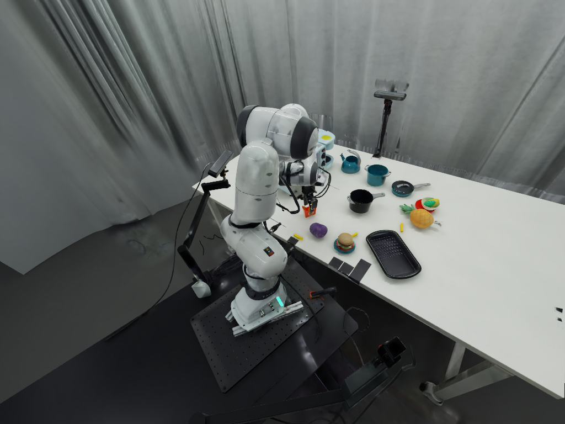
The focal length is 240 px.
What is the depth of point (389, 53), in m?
1.37
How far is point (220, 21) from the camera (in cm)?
175.1
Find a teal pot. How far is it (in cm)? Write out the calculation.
Position in the image: (380, 173)
Edge pixels: (367, 175), (388, 175)
Apparent size = 388 − 367 = 21 px
Real size ≈ 11.7 cm
Depth = focal length × real size ÷ apparent size = 240 × 11.7 ÷ 21 = 133.7 cm
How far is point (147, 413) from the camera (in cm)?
75.0
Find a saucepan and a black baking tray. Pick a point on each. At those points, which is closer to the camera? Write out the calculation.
Saucepan: pixel (358, 196), depth ≈ 129.7 cm
Black baking tray: pixel (393, 261), depth ≈ 103.0 cm
Comparison: 103.0 < 129.7
Closer to the camera: black baking tray
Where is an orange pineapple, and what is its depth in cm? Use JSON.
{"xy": [421, 220], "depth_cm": 109.8}
